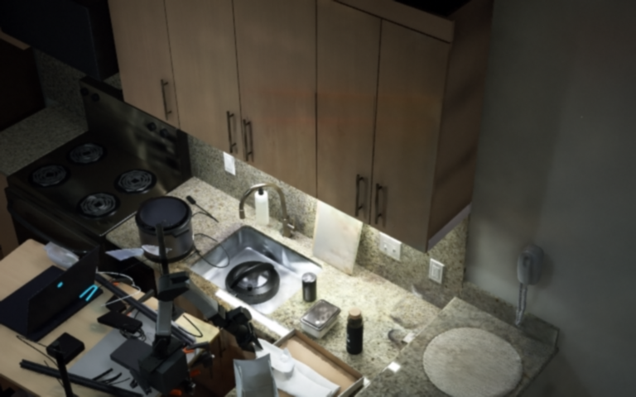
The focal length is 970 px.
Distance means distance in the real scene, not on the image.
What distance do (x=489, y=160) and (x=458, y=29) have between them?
2.230 feet

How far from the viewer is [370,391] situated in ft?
12.425

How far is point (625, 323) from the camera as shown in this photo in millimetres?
3655

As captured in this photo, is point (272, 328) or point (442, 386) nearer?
point (442, 386)

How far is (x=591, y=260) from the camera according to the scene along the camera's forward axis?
360.7cm

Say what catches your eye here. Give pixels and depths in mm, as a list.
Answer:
- cabinet door (210,67): 4002 mm
- laptop (20,315): 4352 mm
- pressure cooker (184,241): 4509 mm

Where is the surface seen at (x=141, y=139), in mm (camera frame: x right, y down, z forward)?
(-930, -312, 5082)

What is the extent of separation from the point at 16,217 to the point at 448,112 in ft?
8.526

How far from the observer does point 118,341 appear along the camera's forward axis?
13.898 ft

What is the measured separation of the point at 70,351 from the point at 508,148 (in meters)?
2.037

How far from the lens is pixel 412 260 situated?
13.964 ft

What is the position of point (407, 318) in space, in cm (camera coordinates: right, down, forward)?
(39.6, 52.8, 425.7)

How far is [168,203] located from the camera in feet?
15.110

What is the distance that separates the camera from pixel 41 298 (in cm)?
414.7

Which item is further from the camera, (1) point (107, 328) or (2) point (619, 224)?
(1) point (107, 328)

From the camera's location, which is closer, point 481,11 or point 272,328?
point 481,11

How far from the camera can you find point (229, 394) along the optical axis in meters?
3.931

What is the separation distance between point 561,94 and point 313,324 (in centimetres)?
148.5
